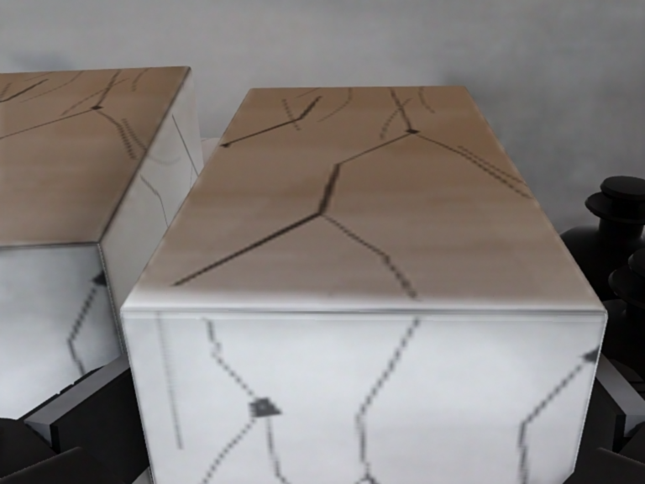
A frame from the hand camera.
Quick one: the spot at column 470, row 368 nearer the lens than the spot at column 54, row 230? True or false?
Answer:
True
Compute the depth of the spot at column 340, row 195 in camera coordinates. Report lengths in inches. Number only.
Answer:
5.5
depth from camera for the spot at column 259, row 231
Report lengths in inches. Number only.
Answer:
4.9
